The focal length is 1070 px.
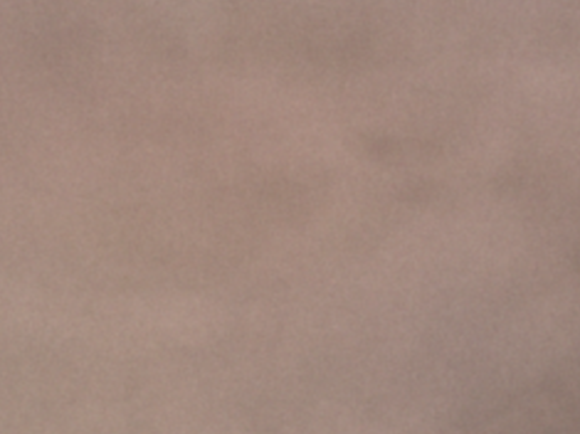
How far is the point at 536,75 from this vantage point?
0.076 m

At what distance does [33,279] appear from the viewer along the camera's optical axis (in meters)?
0.086

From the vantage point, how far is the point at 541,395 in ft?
0.312

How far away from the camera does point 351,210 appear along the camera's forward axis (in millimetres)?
83

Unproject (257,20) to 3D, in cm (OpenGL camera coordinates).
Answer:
(-0.2, 1.3, -7.3)

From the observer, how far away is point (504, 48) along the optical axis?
75 mm

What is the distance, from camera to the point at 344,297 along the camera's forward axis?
8.8 centimetres

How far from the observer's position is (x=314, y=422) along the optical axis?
0.097 m

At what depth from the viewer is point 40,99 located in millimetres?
76

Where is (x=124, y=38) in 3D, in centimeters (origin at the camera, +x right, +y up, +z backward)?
(-1.1, 1.2, -7.4)

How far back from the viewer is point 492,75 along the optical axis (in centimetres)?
7.6

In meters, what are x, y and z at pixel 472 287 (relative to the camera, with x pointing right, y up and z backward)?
(0.015, -0.006, -0.087)
